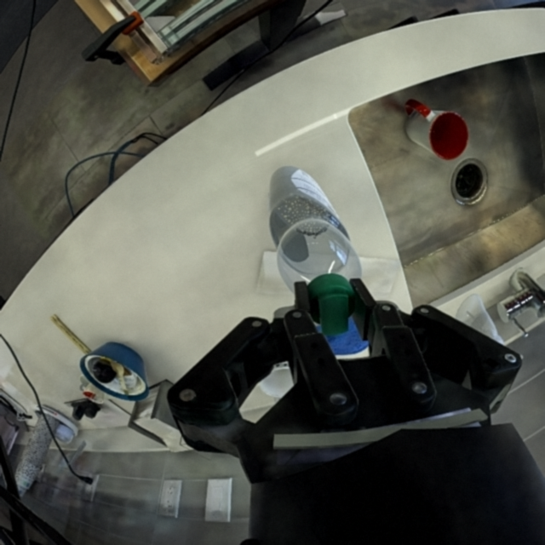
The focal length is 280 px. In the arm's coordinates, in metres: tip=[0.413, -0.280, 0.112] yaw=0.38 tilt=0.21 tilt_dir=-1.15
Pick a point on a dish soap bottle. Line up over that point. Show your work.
Dish soap bottle: pixel (312, 248)
Spot straight below the gripper: (302, 208)
Offset right in the image ≈ -0.009 m (as if seen from straight overhead; perspective puts the point's pixel right of the landing spot)
Offset up in the image ≈ 0.027 m (as if seen from straight overhead; perspective puts the point's pixel below the landing spot)
Image right, in the arm's axes = (cos(yaw), sin(yaw)) = (cos(0.38), sin(0.38)) = (0.929, 0.371)
Image up, in the arm's axes = (-sin(yaw), cos(yaw)) = (-0.371, 0.929)
Move = offset right · image right + offset up · image up = -0.009 · (0.929, 0.371) + 0.027 · (-0.371, 0.929) = (-0.018, 0.022) m
Target = tip + move = (0.413, -0.280) + (-0.018, 0.022) = (0.395, -0.258) m
Distance to move = √((-0.018)² + 0.022²) = 0.028 m
Lined up before the move (within 0.02 m)? 0.028 ≥ 0.02, so no
